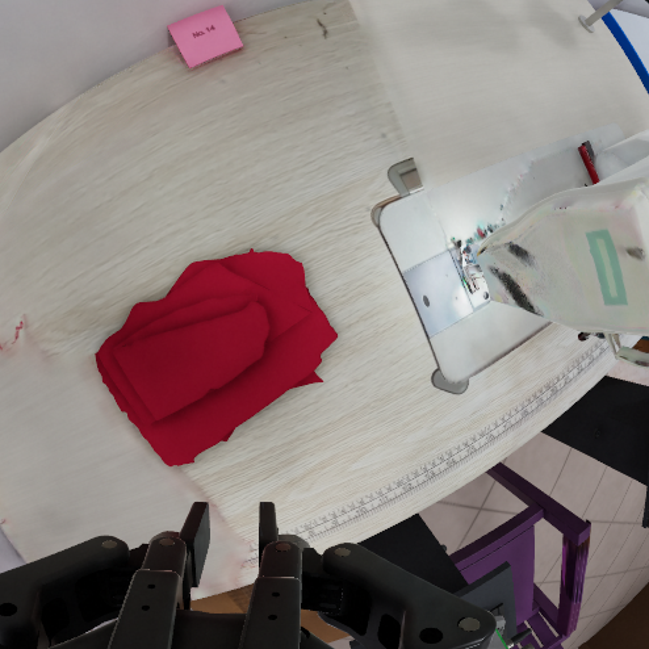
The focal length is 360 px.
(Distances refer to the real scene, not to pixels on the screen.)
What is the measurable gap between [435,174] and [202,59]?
0.249m

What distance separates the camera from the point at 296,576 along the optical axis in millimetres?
84

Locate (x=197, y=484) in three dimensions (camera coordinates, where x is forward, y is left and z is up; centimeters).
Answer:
(29.6, 11.3, -14.8)

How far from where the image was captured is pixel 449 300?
1.072ft

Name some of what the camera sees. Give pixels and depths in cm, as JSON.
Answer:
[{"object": "white sewing machine", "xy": [532, 264], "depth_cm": 20.1}]

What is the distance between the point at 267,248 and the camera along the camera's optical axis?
296 mm

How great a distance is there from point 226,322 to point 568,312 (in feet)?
0.792

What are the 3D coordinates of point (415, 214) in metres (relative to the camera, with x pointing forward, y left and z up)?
(0.317, -0.086, 0.100)

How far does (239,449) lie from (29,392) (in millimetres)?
218

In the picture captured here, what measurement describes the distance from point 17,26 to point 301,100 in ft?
0.849

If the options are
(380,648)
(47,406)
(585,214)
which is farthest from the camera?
(47,406)

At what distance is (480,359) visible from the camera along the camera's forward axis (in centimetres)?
33.6

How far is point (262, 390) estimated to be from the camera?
29.5 cm

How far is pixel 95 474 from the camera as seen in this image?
0.278 meters

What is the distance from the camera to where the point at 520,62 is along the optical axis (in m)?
0.337

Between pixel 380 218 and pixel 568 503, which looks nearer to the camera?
pixel 380 218

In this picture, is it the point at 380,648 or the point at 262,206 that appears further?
the point at 262,206

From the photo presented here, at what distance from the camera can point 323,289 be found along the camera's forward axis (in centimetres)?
30.6
